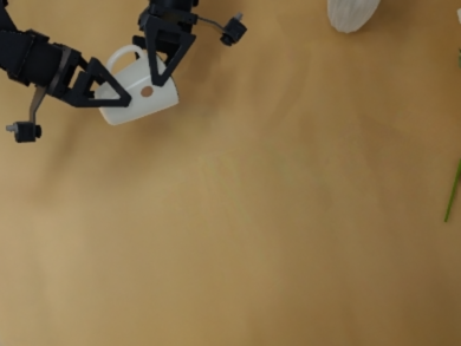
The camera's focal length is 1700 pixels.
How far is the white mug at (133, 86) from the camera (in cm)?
222.7
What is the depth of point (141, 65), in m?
2.223
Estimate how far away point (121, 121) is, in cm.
223.0
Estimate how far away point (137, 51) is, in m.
2.222
